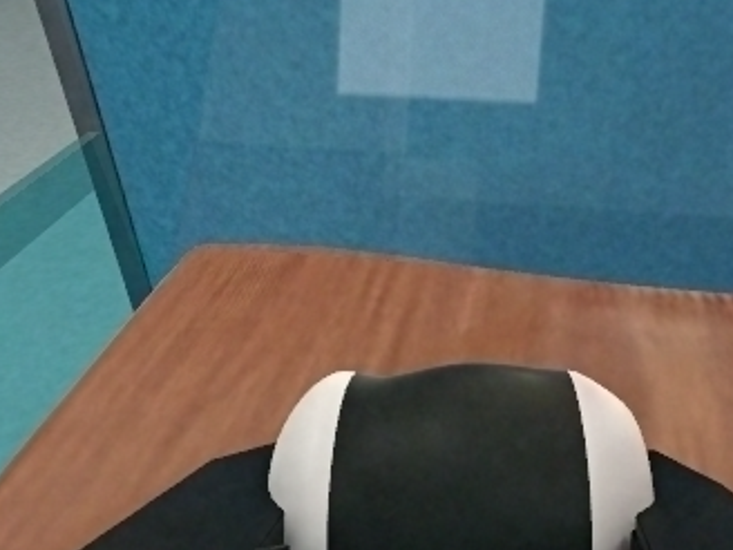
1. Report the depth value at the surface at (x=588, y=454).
Approx. 56 mm.
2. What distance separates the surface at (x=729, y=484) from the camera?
Approx. 102 mm.
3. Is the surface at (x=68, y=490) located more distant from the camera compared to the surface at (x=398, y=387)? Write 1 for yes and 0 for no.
1
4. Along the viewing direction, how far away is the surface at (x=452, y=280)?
Approx. 158 mm.
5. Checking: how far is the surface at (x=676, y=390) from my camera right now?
Approx. 120 mm.
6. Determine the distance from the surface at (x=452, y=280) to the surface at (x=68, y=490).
Approx. 89 mm.
